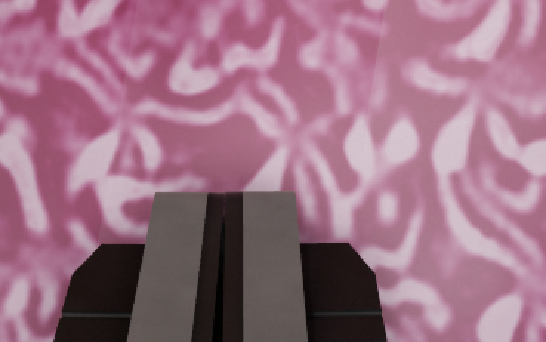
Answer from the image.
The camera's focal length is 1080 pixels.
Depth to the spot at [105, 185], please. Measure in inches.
4.6 in
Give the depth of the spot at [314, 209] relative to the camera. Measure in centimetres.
11.9 cm
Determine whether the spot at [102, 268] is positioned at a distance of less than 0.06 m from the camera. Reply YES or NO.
NO
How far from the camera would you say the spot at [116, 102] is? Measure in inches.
4.7 in
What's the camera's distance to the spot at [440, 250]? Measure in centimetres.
11.7 cm
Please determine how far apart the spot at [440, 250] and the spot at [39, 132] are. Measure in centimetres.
4.5 cm
